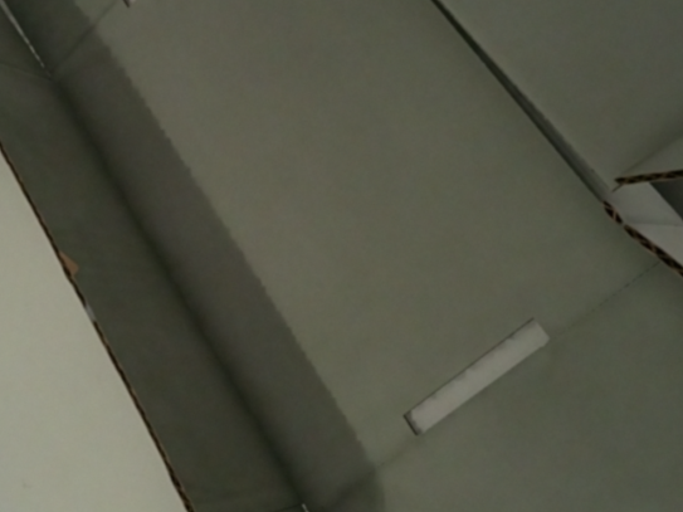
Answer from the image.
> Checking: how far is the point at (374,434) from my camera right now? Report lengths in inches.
The point at (374,434) lies at roughly 7.5 inches from the camera.
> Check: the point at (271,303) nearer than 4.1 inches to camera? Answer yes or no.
no
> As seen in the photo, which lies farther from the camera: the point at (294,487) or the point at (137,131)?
Out of the point at (294,487) and the point at (137,131), the one further from the camera is the point at (137,131).
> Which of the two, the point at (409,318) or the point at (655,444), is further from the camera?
Ranking the point at (409,318) and the point at (655,444) by depth, the farther comes out as the point at (409,318).
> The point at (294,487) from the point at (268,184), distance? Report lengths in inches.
Going straight from the point at (294,487) to the point at (268,184) covers 2.8 inches.
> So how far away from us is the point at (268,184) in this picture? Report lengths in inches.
In camera coordinates, the point at (268,184) has a depth of 8.2 inches.
